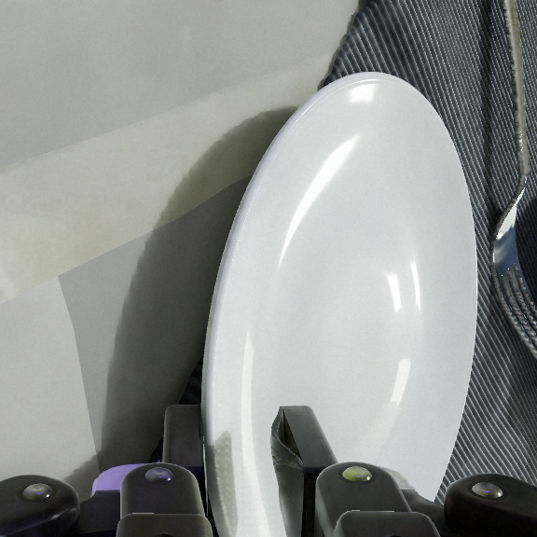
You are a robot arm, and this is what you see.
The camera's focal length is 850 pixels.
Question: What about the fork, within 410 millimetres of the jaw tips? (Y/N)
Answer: Y

